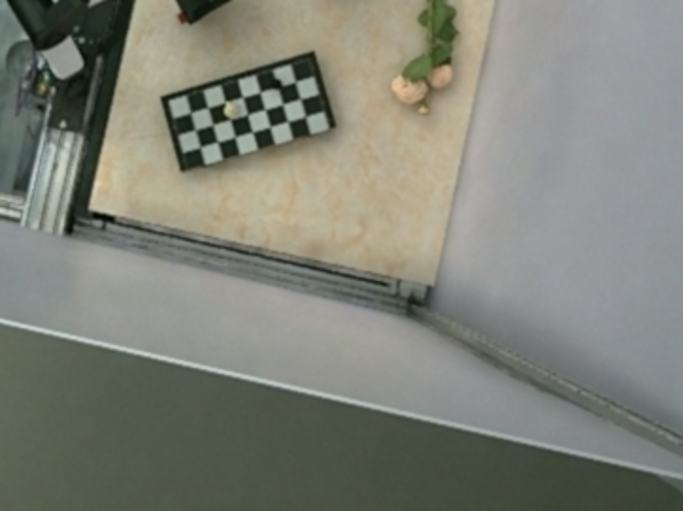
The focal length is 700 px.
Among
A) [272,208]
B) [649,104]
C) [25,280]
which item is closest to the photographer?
[25,280]

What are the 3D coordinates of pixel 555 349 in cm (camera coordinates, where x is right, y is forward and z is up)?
(23.1, 86.3, -10.3)

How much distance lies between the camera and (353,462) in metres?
2.204

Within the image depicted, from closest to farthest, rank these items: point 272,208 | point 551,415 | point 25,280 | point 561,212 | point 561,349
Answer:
1. point 551,415
2. point 25,280
3. point 561,349
4. point 561,212
5. point 272,208

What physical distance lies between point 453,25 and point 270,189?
47.9 centimetres

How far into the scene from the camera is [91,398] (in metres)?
2.110

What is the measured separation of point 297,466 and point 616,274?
1605mm

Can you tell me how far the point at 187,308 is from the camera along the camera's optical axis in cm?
74.2

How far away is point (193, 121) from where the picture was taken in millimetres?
1334

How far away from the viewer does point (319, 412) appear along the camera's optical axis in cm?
218.8

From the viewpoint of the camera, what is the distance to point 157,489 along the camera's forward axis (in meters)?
2.142

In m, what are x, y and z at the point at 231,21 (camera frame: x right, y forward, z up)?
(-0.224, 1.373, 0.476)

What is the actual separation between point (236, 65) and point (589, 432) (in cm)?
103.8

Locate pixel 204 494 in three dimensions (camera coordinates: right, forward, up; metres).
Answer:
(-0.429, 2.159, -0.735)

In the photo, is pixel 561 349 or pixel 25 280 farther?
pixel 561 349

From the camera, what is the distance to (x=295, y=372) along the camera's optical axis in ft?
1.759

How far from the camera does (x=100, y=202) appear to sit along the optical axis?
1.357 meters

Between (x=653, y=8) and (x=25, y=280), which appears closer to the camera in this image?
(x=25, y=280)

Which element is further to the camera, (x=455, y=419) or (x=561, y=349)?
(x=561, y=349)

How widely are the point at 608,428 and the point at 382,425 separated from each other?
5.424 feet

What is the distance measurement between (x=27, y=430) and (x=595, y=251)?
187.2 centimetres

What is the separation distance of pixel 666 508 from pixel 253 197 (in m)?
1.643

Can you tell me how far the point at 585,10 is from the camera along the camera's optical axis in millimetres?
976
